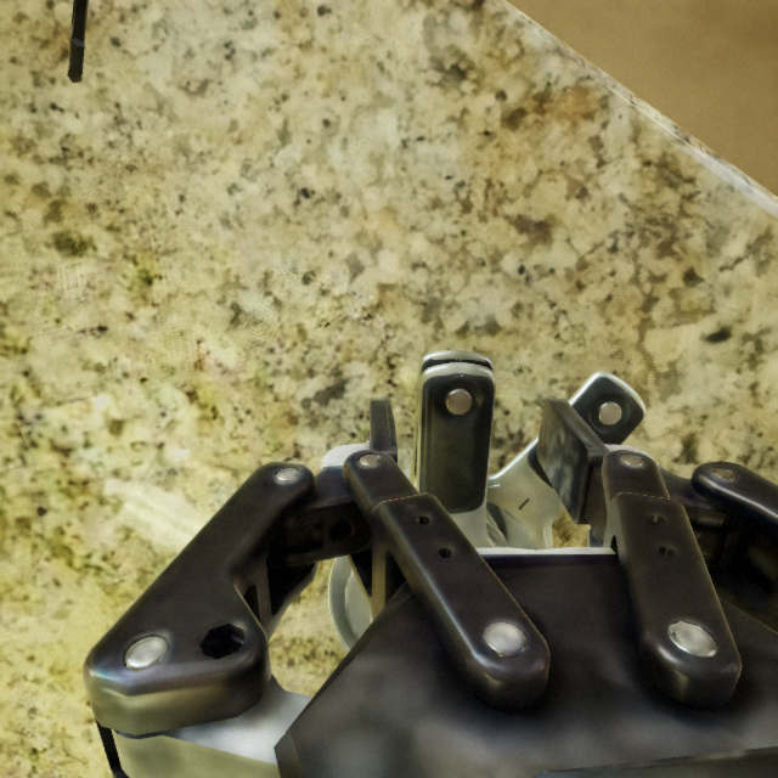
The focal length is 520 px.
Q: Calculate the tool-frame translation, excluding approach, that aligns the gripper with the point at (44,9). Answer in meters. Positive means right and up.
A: -0.160, 0.135
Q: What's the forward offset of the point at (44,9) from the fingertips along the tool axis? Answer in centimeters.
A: 10.6
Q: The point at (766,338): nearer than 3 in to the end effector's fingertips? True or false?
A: false
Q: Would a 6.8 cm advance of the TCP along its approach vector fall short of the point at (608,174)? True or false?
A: true
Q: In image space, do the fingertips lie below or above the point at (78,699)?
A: above
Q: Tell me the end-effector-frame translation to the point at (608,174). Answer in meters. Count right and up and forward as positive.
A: 0.074, 0.074, 0.089
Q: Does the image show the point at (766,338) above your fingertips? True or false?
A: true
